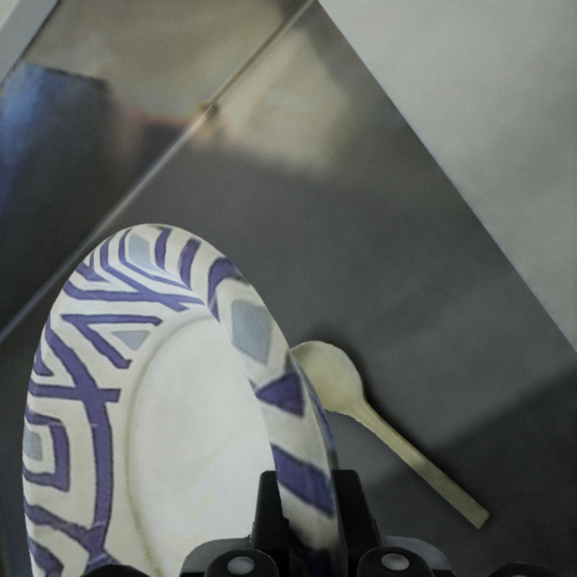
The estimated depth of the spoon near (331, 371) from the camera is 0.36 metres.
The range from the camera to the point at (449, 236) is 0.33 metres.
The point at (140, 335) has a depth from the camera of 0.20 metres.
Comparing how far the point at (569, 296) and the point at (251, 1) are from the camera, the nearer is the point at (569, 296).
